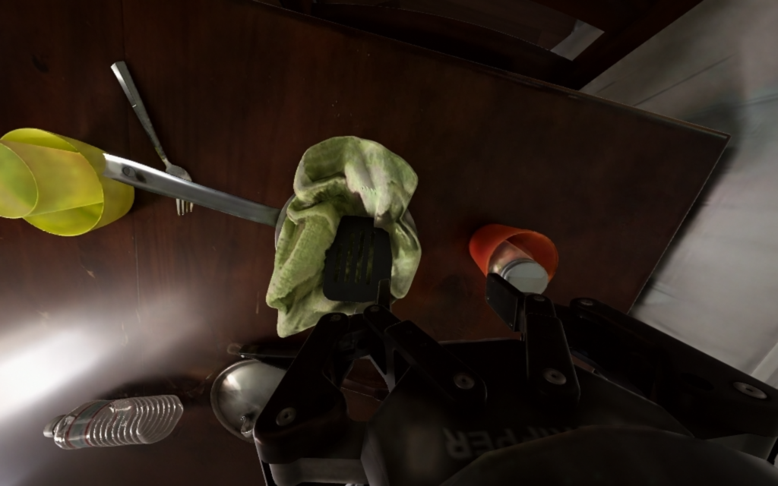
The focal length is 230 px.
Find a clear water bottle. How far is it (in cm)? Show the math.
Location: (107, 427)
Edge pixels: (116, 399), (120, 444)
Size in pixels = sqrt((120 - 116)^2 + (444 - 399)^2) = 45 px
True size: about 7.1 cm
Distance = focal length * true size / size in pixels = 230 * 7.1 / 45 = 36.3 cm
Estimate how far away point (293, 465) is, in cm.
6.0
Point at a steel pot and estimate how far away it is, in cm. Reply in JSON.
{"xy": [246, 210], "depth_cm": 24.4}
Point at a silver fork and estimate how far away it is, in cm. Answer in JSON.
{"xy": [123, 70], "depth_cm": 27.1}
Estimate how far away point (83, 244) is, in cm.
33.2
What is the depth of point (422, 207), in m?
0.317
